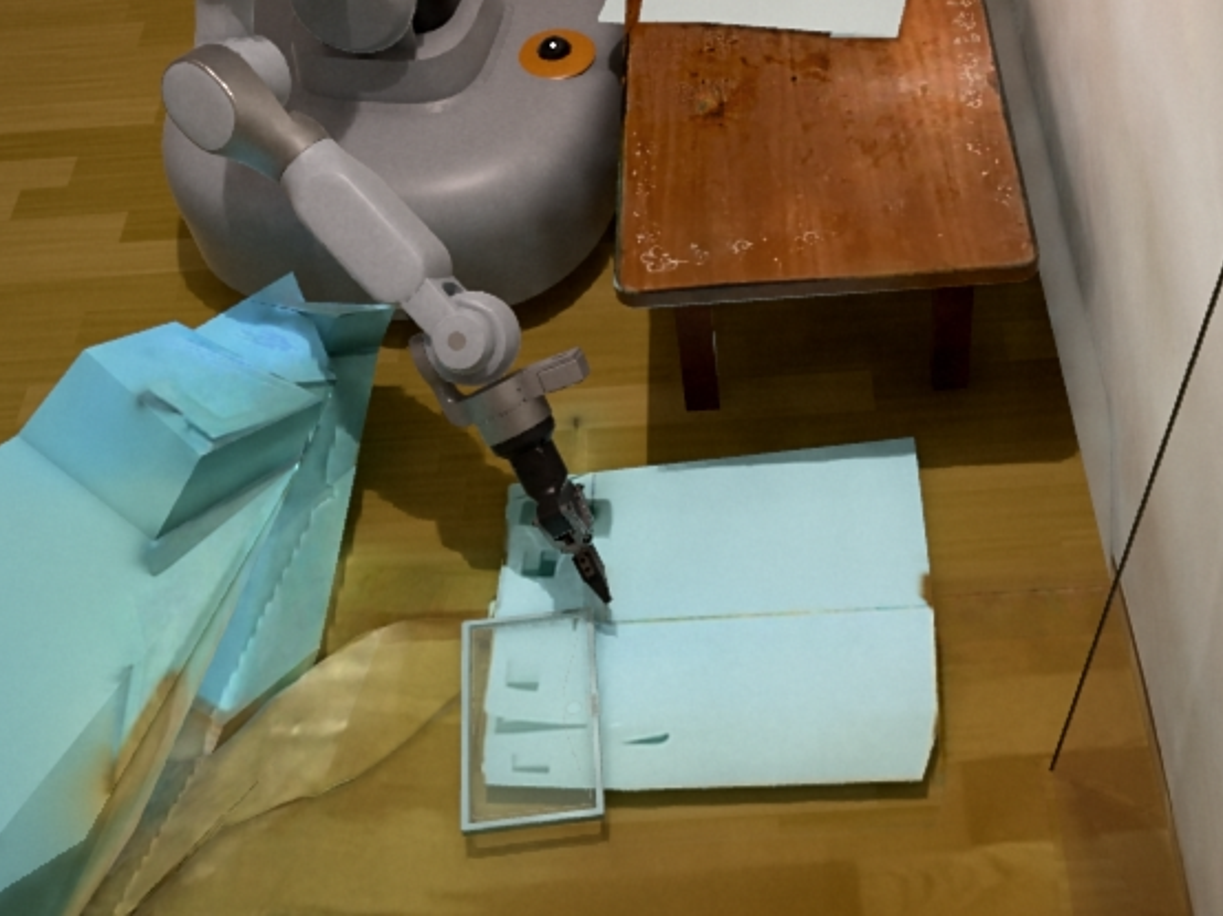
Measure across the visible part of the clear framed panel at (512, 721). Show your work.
True size ≈ 13.8 cm
Opposite edges: (461, 724), (600, 718)
Apparent size = √((600 − 461)² + (724 − 718)²) = 139 px
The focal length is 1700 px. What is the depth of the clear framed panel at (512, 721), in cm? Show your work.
Depth = focal length × true size ÷ apparent size = 1700 × 13.8 ÷ 139 = 168.8 cm
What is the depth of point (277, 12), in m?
2.17
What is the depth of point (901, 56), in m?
1.92
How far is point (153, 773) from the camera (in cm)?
163.3
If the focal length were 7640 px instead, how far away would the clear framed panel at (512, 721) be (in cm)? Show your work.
Depth = focal length × true size ÷ apparent size = 7640 × 13.8 ÷ 139 = 758.5 cm
